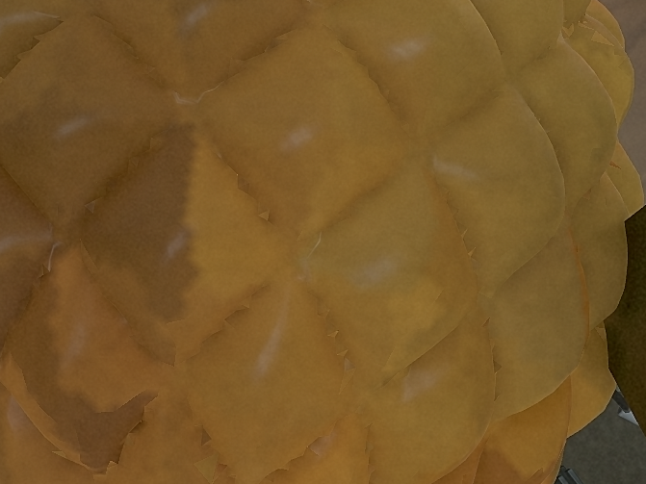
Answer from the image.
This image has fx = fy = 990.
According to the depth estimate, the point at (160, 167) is 0.067 meters from the camera.
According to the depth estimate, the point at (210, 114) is 0.069 meters from the camera.
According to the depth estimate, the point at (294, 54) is 0.070 meters from the camera.
